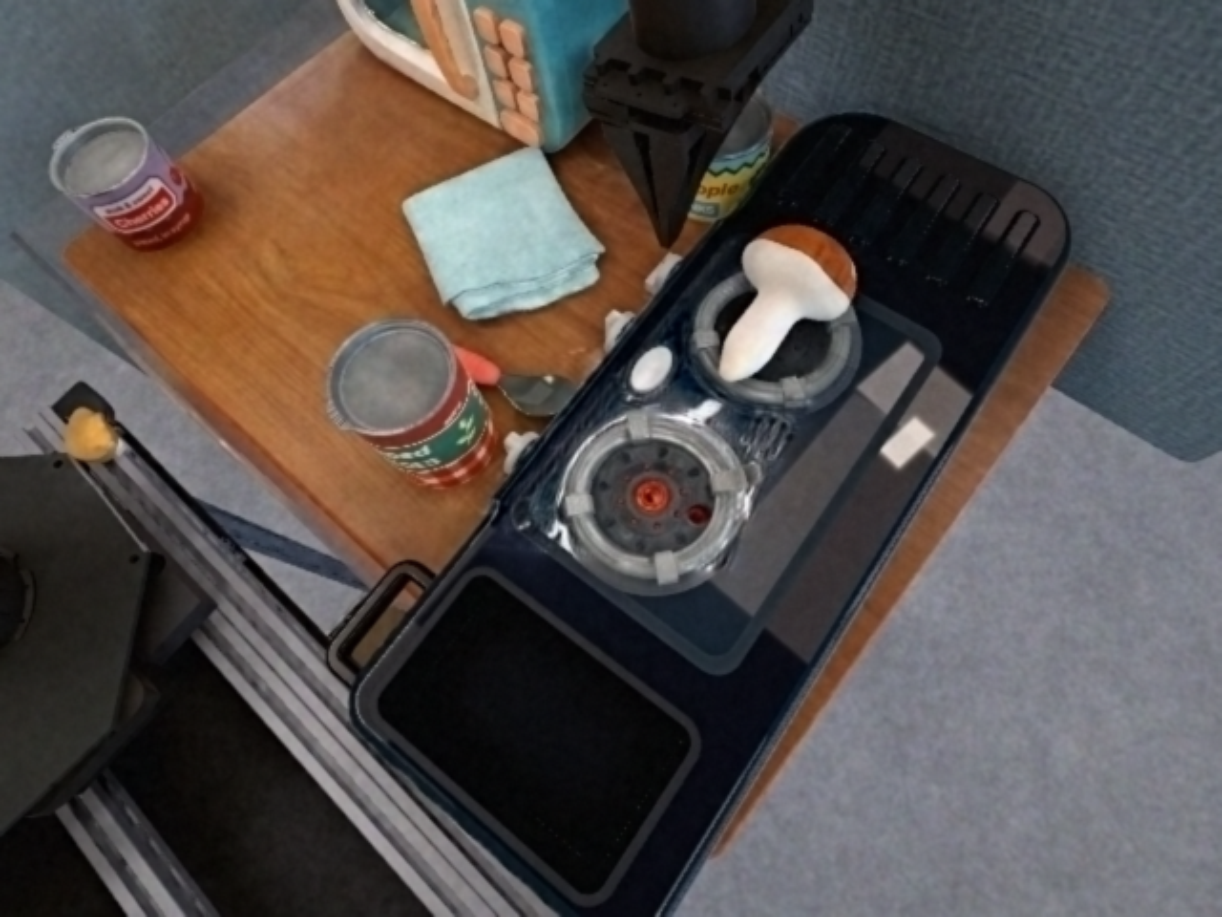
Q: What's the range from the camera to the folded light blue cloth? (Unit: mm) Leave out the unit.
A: 440
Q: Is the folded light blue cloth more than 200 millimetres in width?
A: no
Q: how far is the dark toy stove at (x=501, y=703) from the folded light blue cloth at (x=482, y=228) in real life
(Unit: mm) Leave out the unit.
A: 302
